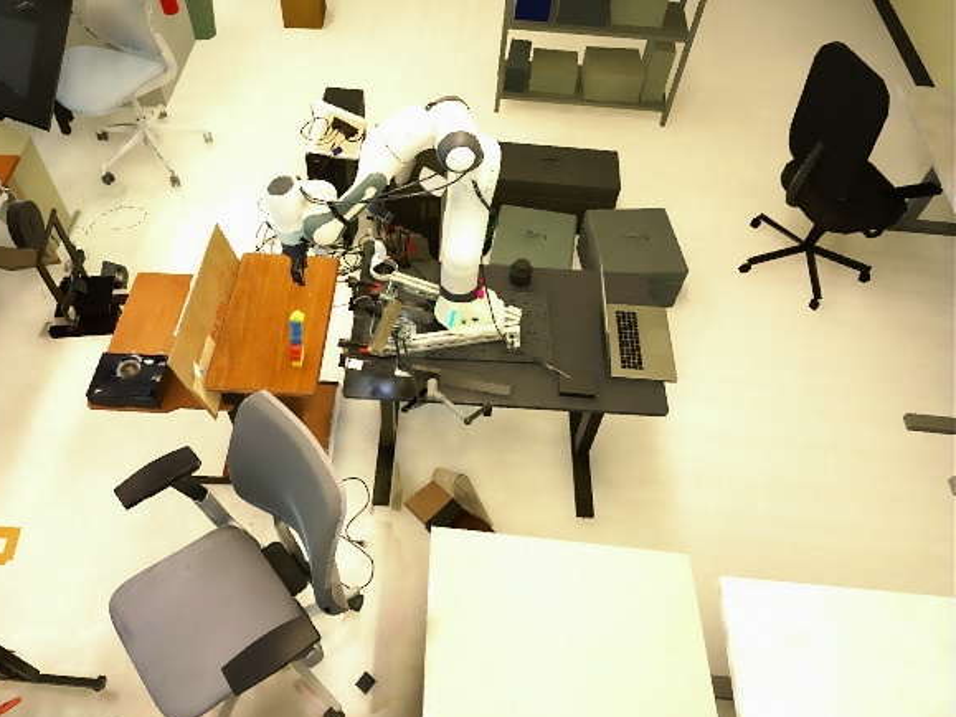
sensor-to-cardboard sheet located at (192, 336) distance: 2.21 m
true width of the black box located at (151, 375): 0.24 m
